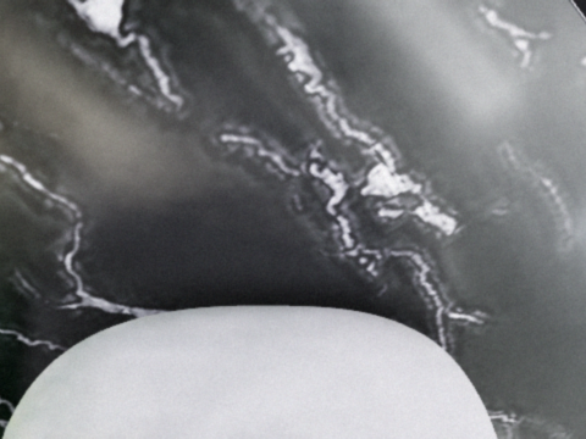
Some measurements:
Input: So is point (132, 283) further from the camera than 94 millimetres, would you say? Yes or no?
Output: Yes.
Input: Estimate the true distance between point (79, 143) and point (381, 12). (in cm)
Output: 6.8 centimetres
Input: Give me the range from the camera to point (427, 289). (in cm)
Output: Approximately 22.4 centimetres.
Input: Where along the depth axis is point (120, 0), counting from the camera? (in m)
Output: Close to 0.175 metres.
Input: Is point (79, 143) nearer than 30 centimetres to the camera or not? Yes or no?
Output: Yes.
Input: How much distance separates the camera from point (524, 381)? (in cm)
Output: I'd estimate 24.6 centimetres.
